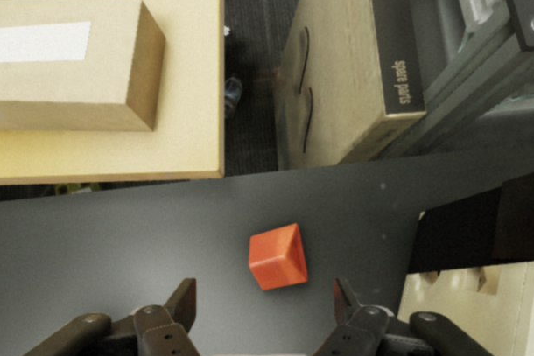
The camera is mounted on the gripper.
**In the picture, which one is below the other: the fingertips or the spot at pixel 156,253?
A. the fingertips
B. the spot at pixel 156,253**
A

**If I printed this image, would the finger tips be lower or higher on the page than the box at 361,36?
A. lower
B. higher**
A

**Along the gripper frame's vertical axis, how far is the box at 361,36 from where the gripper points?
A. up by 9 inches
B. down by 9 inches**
A

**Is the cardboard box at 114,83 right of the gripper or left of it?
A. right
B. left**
B

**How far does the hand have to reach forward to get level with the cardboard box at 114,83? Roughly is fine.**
3 inches.

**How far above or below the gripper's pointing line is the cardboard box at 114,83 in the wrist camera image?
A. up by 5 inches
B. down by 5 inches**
A

